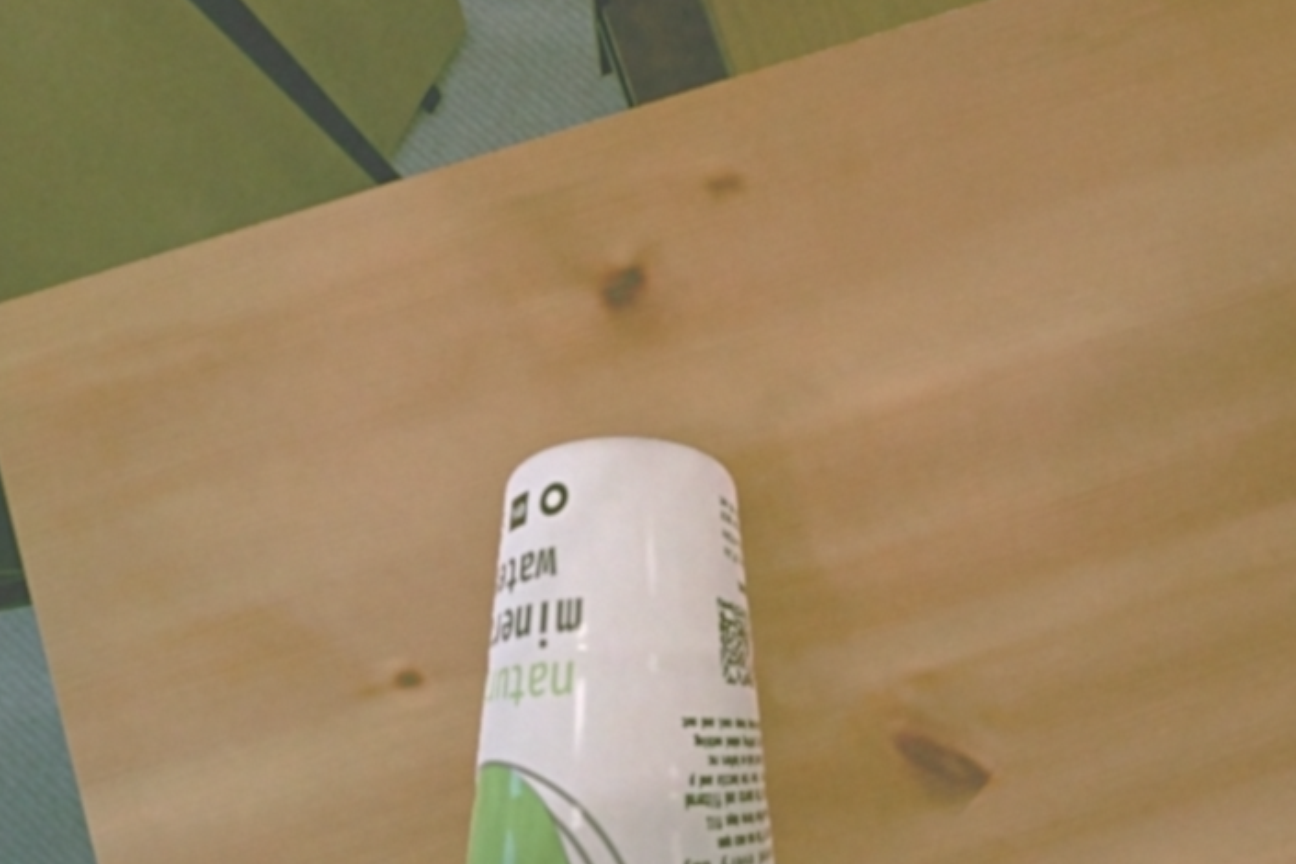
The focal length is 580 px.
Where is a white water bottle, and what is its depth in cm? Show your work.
Location: (589, 703)
Endpoints: (476, 784), (764, 784)
Size in the image = 764 - 476 = 288 px
Physical size ≈ 5.6 cm
Depth = focal length × physical size / size in the image = 580 × 5.6 / 288 = 11.3 cm
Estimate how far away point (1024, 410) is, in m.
0.214
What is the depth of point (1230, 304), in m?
0.216
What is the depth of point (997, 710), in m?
0.208
